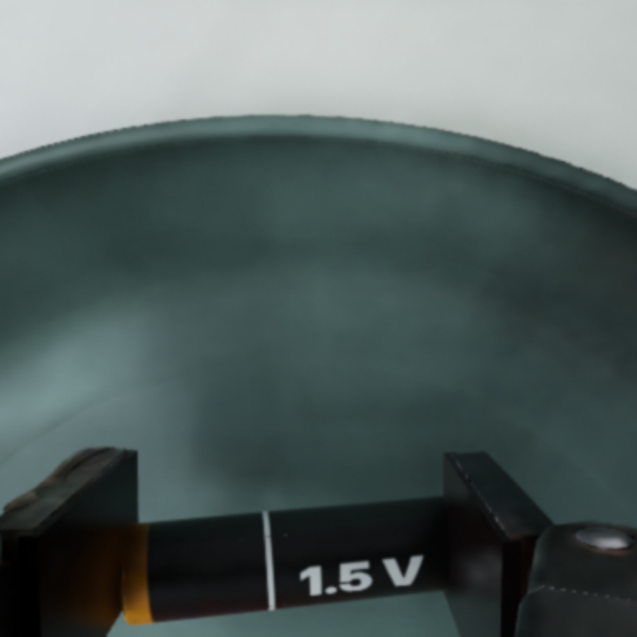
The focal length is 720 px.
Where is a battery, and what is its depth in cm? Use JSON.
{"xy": [201, 586], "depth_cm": 10.0}
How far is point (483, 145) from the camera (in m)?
0.097
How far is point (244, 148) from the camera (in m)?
0.105
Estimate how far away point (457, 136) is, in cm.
9.7
